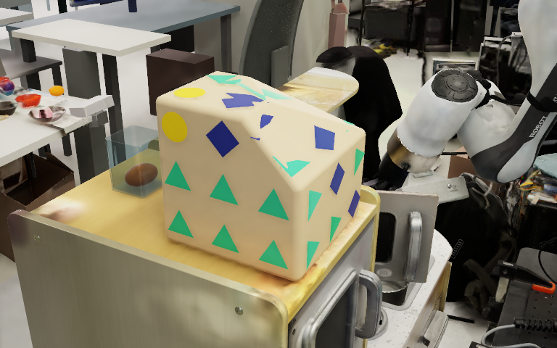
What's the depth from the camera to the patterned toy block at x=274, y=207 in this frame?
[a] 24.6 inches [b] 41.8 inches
a
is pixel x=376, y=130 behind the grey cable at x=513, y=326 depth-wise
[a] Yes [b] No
a
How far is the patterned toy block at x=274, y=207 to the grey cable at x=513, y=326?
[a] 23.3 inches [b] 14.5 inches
a
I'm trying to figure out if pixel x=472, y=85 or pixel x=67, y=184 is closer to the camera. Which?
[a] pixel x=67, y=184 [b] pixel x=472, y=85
b
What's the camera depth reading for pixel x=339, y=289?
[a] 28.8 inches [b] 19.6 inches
a
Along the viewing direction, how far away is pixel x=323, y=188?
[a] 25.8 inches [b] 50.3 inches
a
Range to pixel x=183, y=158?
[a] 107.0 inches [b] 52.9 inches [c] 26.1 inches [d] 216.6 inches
c
